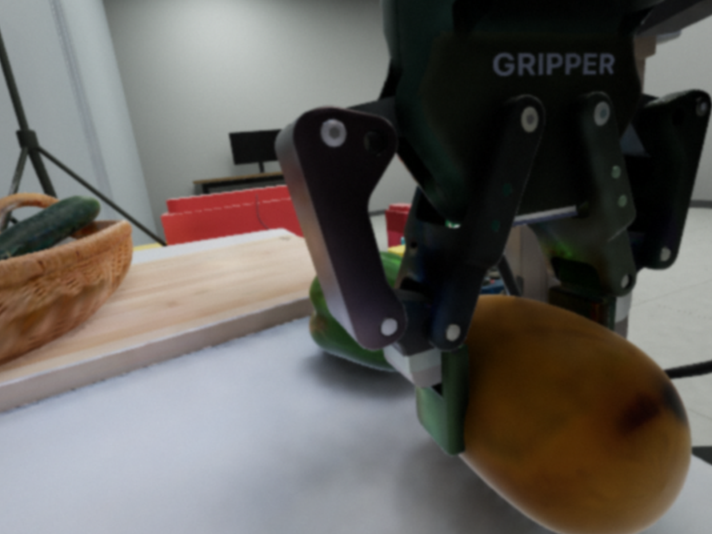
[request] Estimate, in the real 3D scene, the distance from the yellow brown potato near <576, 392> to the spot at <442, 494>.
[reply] about 7.9cm
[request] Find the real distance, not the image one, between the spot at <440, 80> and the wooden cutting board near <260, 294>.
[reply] about 29.0cm
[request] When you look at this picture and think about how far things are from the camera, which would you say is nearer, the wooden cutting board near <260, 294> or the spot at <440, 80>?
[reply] the spot at <440, 80>
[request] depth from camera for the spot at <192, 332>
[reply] about 28.2cm
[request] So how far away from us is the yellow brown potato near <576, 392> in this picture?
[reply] about 9.4cm
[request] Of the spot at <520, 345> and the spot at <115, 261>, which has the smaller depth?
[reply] the spot at <520, 345>
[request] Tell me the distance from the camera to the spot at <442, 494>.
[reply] about 14.5cm
